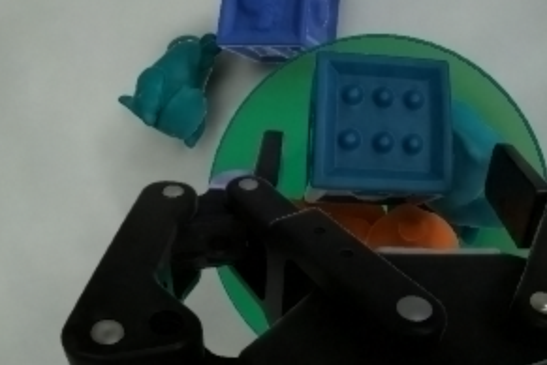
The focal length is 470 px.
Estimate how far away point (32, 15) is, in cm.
41.4
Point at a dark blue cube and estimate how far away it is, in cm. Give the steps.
Pixel: (352, 149)
Edge pixels: (308, 126), (452, 133)
Apparent size = sqrt((452 - 308)^2 + (133 - 126)^2) = 144 px
Real size: about 5.8 cm
Distance = focal length * real size / apparent size = 470 * 5.8 / 144 = 18.9 cm
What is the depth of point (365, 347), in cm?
7.0
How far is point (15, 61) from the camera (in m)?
0.419
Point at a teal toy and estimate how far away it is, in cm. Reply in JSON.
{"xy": [168, 93], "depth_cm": 28.3}
